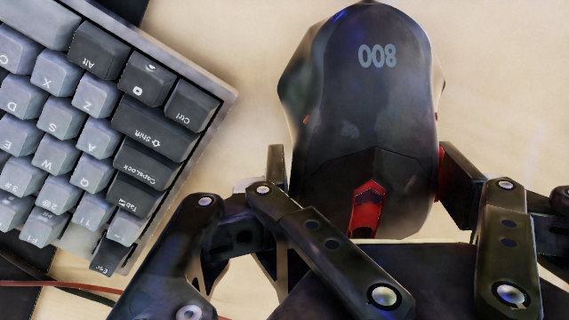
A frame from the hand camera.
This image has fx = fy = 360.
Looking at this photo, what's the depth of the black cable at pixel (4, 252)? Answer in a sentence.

From where the picture was taken, the black cable at pixel (4, 252) is about 24.0 cm away.

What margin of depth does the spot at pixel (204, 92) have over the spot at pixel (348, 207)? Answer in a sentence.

The extra depth of the spot at pixel (204, 92) over the spot at pixel (348, 207) is 3.9 cm.

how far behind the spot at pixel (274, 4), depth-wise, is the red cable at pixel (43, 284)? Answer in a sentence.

The red cable at pixel (43, 284) is farther from the camera than the spot at pixel (274, 4) by 6.2 cm.

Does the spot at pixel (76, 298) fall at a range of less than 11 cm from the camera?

No

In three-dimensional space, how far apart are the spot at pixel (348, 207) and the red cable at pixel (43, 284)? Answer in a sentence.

Measured point to point, the spot at pixel (348, 207) and the red cable at pixel (43, 284) are 21.9 cm apart.

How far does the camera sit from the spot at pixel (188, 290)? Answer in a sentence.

Along the camera's viewing axis, the spot at pixel (188, 290) is 8.2 cm out.

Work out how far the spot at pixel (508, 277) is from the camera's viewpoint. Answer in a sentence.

The picture puts the spot at pixel (508, 277) at a depth of 7.7 cm.

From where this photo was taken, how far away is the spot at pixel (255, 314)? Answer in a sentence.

The spot at pixel (255, 314) has a depth from the camera of 27.7 cm.

